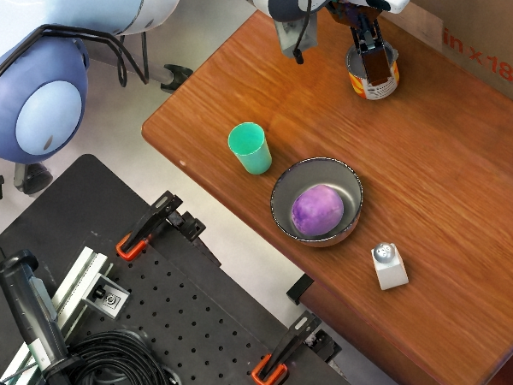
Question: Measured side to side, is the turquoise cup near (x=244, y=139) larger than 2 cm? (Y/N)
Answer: Y

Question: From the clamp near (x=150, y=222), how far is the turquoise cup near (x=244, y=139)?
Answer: roughly 17 cm

